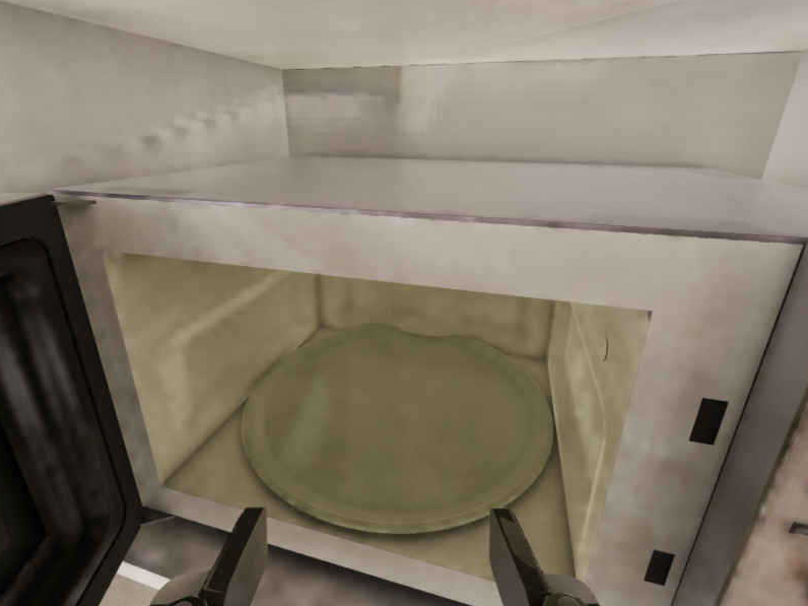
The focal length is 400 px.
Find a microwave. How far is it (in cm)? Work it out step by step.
Position in the image: (423, 433)
Opposite edges: (244, 409), (550, 451)
Size in pixels = sqrt((550 - 244)^2 + (451 - 409)^2) = 309 px
Real size: about 28.1 cm
Depth = focal length * real size / size in pixels = 400 * 28.1 / 309 = 36.4 cm
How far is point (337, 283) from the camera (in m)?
0.560
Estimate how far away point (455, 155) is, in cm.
49.5
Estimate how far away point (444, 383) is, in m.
0.442
